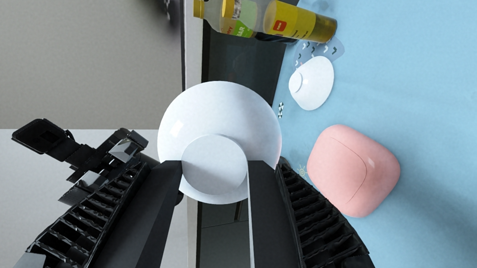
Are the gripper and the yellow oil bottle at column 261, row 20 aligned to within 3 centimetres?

no

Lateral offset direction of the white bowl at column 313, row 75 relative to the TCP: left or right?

right

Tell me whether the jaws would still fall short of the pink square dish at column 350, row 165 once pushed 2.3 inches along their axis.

yes

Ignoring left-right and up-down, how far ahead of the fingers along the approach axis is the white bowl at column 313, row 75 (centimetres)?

23.6 centimetres

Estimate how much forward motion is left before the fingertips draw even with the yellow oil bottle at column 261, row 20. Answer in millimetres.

241 millimetres

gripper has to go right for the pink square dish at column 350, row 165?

yes

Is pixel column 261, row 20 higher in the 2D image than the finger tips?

yes

